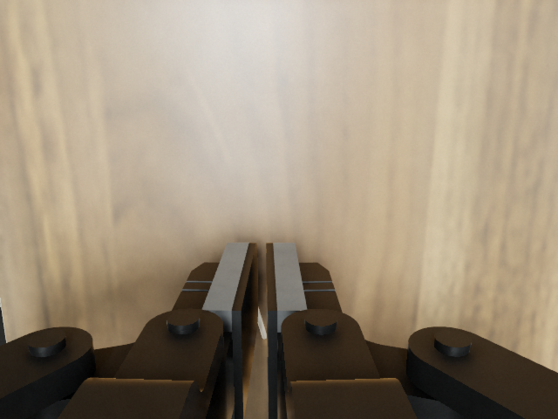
- pixel <363, 328> z distance from camera: 13.5 centimetres
- camera depth of pixel <159, 271>: 13.1 centimetres
- lens-to-pixel <352, 51> distance: 11.6 centimetres
- pixel <53, 80> / pixel <234, 128> distance: 4.3 centimetres
- depth to pixel <234, 128>: 12.1 centimetres
